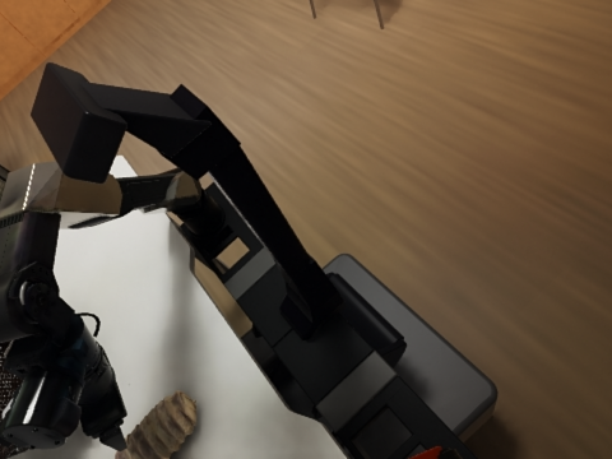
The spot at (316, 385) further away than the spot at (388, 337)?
No
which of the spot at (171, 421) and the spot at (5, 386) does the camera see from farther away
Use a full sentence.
Between the spot at (5, 386) and the spot at (171, 421), the one that lies farther from the camera is the spot at (5, 386).
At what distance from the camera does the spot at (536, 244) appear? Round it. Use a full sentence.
The camera sees the spot at (536, 244) at a depth of 135 centimeters.
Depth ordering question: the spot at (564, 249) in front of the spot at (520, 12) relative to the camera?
Yes
